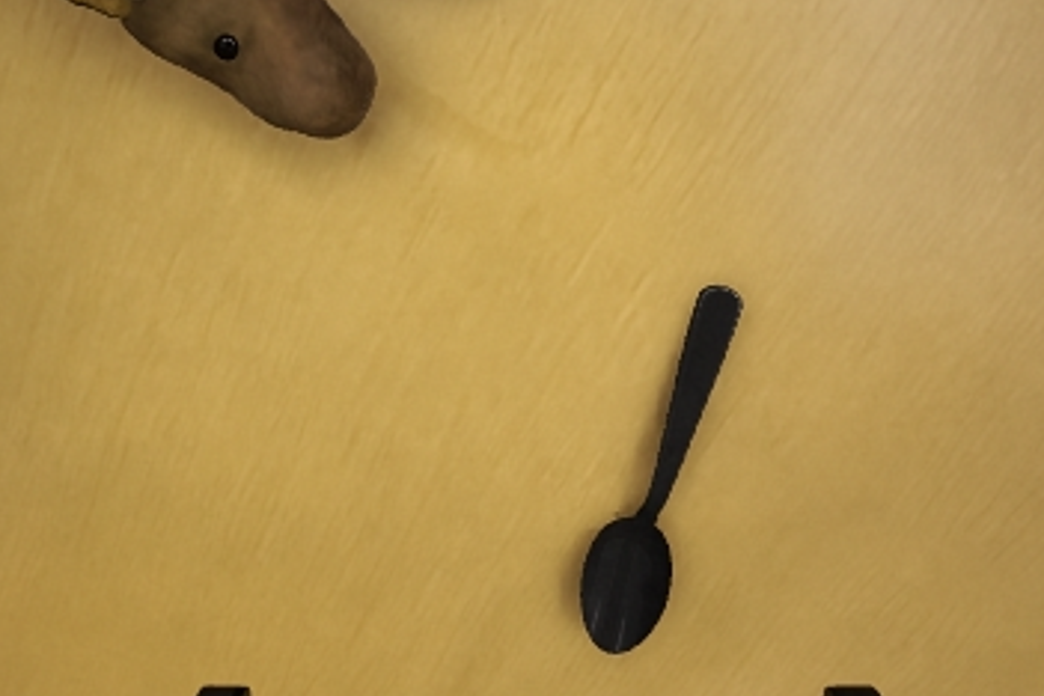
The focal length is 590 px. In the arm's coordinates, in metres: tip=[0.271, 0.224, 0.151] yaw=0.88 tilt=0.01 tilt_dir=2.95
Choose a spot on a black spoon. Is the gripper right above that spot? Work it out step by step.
Black spoon: pixel (626, 620)
Spot straight below the gripper: (518, 365)
Error right in the image ≈ 0.044 m
Error up in the image ≈ -0.108 m
Image right, in the arm's axes = (cos(yaw), sin(yaw)) = (cos(0.88), sin(0.88)) = (0.637, 0.771)
Image up, in the arm's axes = (-sin(yaw), cos(yaw)) = (-0.771, 0.637)
Move = error right * image right + error up * image up = 0.044 * (0.637, 0.771) + (-0.108) * (-0.771, 0.637) = (0.111, -0.035) m
Target = tip + move = (0.271, 0.224) + (0.111, -0.035) = (0.382, 0.189) m
Length of the move = sqrt(0.111^2 + (-0.035)^2) = 0.116 m
Lined up (within 0.02 m)? 0.116 >= 0.02, so no
